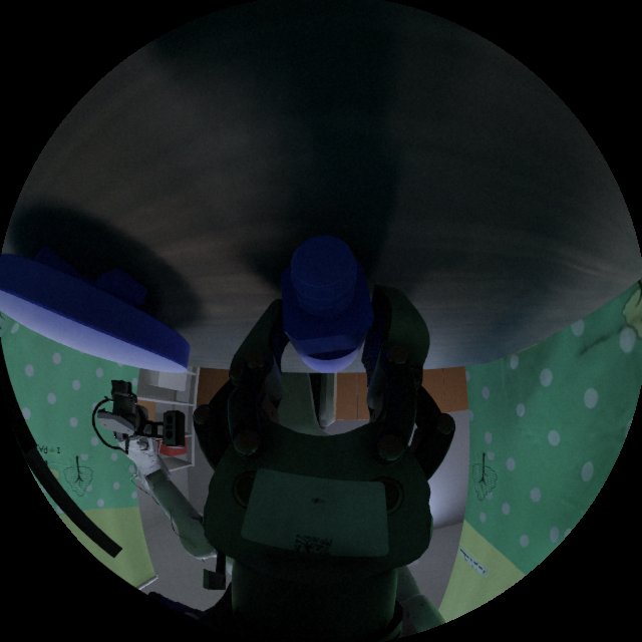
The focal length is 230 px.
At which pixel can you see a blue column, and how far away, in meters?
(318, 324), 0.085 meters

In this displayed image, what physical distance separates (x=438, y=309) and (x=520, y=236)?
0.09 m

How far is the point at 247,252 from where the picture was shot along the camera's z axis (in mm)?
98

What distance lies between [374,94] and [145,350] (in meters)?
0.14

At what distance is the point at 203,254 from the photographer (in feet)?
0.32

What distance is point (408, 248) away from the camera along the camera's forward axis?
0.302 feet

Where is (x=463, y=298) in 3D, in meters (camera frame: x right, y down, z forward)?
(0.098, -0.015, 0.133)

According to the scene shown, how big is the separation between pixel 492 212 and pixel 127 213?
0.15 metres

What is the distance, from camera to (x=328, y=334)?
83mm

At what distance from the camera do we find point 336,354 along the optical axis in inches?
4.06

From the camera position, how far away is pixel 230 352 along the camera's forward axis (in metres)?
0.30

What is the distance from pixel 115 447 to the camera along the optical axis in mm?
227

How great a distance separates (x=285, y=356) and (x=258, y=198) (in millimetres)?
255

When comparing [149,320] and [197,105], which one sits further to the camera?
[149,320]

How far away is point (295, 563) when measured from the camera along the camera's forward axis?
3.5 cm

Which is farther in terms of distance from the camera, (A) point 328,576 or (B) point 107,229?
(B) point 107,229

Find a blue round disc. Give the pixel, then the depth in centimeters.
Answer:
(108, 328), 6.9 centimeters

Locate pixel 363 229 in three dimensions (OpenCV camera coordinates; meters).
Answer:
(0.017, -0.036, 0.083)

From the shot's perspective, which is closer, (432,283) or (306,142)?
(306,142)
